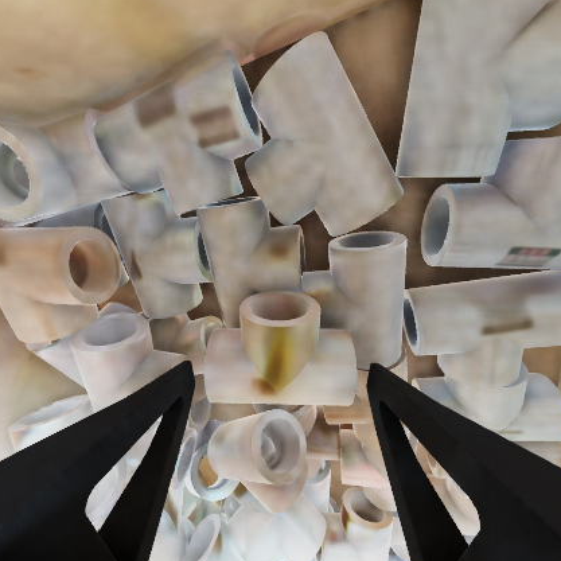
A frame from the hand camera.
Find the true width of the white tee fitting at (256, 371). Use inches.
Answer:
2.4
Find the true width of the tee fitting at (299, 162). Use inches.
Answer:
1.8
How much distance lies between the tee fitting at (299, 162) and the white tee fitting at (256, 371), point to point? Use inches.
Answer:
3.2
